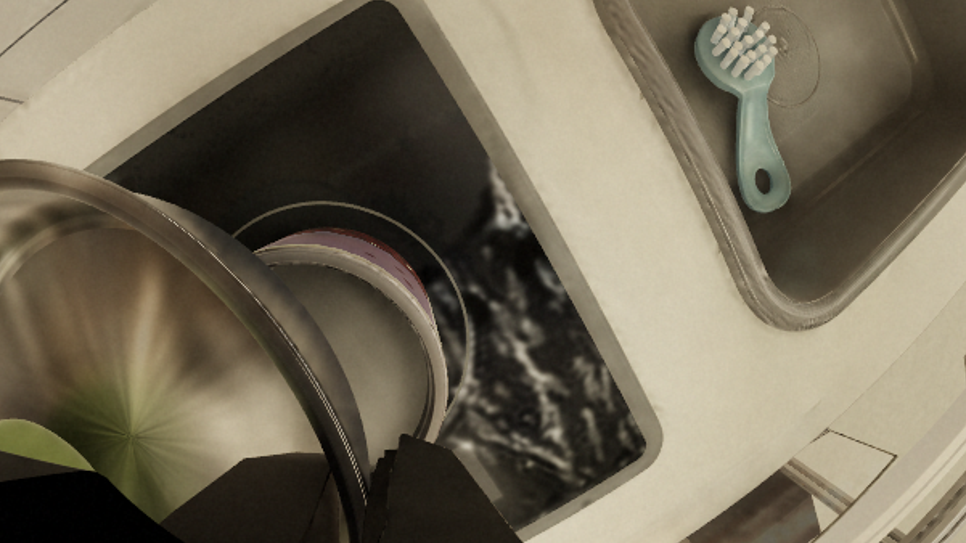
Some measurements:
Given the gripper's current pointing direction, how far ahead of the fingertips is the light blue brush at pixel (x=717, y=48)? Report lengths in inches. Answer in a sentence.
The approach depth from the fingertips to the light blue brush at pixel (x=717, y=48) is about 6.2 inches.
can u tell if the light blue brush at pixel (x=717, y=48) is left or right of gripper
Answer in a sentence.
With the gripper as reference, the light blue brush at pixel (x=717, y=48) sits to the right.
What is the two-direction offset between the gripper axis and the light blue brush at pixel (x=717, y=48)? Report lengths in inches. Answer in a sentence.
To line the gripper up with the light blue brush at pixel (x=717, y=48) in its own frame, it should move 5.8 inches to the right and 4.3 inches up.
